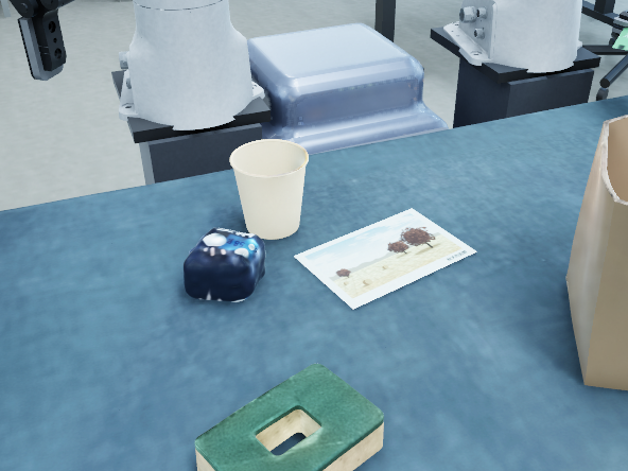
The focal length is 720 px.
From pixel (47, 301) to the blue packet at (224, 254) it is 0.16 m.
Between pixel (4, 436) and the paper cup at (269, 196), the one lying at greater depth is the paper cup at (269, 196).
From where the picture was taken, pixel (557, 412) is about 0.51 m away.
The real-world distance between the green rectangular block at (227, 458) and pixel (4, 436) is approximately 0.17 m.
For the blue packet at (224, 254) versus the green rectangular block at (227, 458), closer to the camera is the green rectangular block.
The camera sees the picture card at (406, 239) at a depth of 0.69 m.
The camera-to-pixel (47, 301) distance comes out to 0.62 m.
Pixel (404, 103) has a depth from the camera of 1.01 m.
